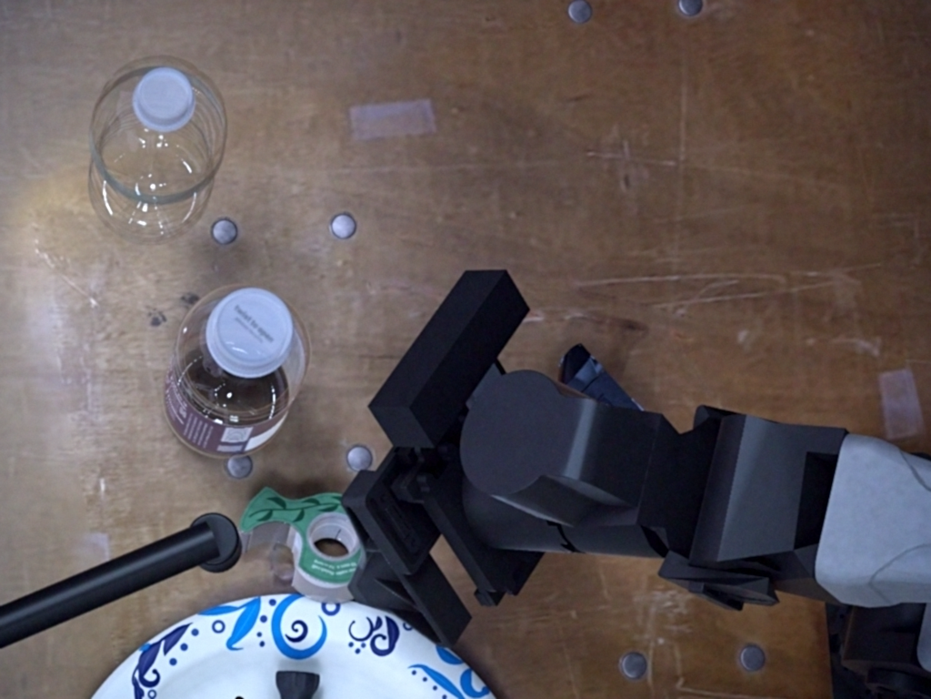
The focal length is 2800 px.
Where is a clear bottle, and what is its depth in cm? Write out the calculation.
Position in the image: (134, 175)
Edge pixels: (88, 135), (220, 164)
Size in pixels = √((220 - 88)² + (164 - 135)²) = 135 px
Physical size ≈ 6.5 cm
Depth = focal length × physical size / size in pixels = 2800 × 6.5 / 135 = 134.8 cm
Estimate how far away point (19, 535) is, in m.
1.44
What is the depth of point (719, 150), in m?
1.54
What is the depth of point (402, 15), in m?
1.52
